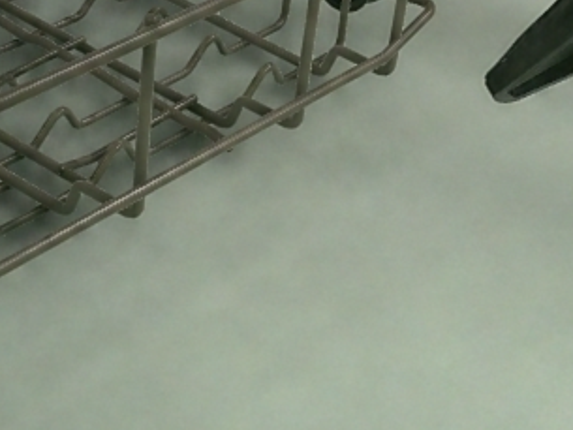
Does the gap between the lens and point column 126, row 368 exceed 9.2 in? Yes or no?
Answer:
yes
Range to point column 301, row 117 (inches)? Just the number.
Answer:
23
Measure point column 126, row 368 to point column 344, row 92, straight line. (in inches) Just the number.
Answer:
8
